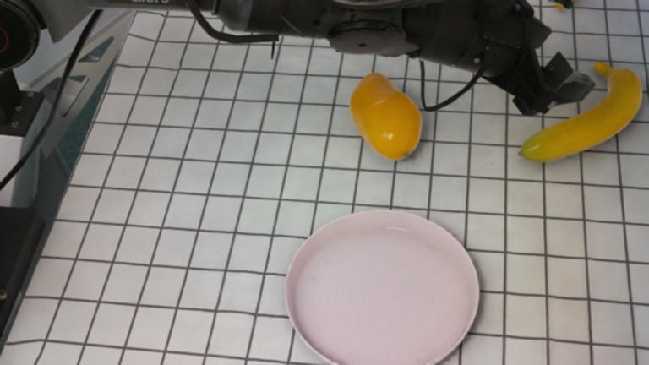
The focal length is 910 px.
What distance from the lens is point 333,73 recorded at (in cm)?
108.9

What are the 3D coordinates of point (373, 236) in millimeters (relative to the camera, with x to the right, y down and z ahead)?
(50, 55, 929)

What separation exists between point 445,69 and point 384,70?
0.073 metres

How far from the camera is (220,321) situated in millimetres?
878

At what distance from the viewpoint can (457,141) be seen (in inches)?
39.67

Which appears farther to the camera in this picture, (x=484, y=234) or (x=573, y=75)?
(x=484, y=234)

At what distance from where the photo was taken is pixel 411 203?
0.957 metres

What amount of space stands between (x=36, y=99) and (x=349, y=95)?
371mm

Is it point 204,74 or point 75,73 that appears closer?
point 204,74

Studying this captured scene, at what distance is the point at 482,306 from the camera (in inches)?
34.36

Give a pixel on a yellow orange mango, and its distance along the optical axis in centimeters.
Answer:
(373, 111), 97.0 centimeters

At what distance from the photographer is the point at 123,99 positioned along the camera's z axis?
42.66 inches

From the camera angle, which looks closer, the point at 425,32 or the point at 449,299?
the point at 425,32

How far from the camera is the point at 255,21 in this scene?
0.619m

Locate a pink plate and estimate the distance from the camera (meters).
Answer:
(356, 260), 0.912 meters

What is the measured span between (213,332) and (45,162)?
57.6cm

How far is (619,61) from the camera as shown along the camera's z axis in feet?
3.518

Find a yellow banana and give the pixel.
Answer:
(553, 136)

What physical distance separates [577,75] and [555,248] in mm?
233

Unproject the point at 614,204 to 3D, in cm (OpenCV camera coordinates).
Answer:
(29.9, 2.3, 94.0)
